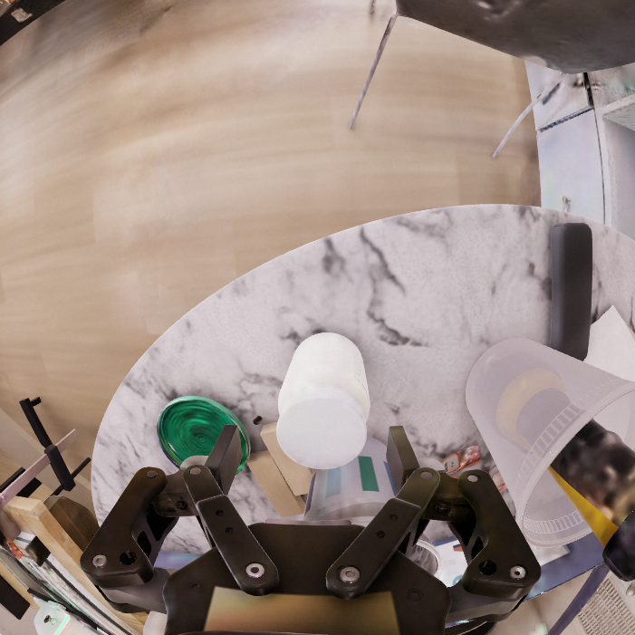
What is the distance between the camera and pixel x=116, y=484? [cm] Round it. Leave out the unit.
31
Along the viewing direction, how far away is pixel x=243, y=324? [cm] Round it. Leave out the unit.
25
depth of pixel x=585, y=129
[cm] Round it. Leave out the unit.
52
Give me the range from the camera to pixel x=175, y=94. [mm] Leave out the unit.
852
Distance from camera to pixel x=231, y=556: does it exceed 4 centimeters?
yes
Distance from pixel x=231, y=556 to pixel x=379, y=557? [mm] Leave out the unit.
42
